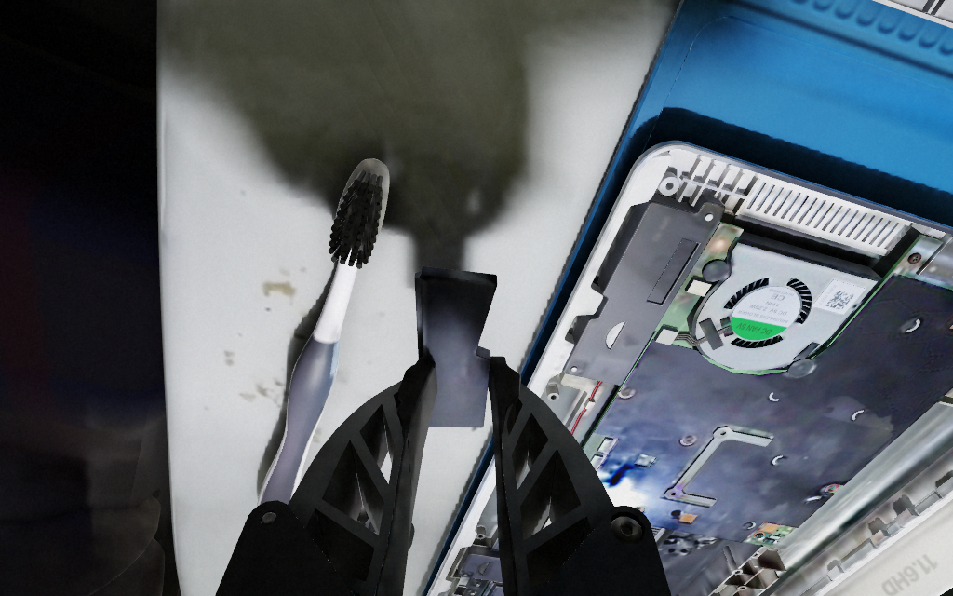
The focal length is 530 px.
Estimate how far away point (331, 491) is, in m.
0.107
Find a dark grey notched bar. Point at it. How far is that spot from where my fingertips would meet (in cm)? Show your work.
Where the fingertips would meet: pixel (455, 378), depth ≈ 15.7 cm
Dark grey notched bar: pixel (453, 293), depth ≈ 13.4 cm
Forward = object depth - fingertip depth = 13.4 - 15.7 = -2.3 cm
Right of the fingertips ≈ 0.1 cm
Down from the fingertips ≈ -2.5 cm
Straight-line distance = √(forward² + right² + down²) = √((-2.3)² + 0.1² + (-2.5)²) = 3.4 cm
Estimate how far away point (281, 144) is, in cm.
15.7
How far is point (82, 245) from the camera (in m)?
0.434
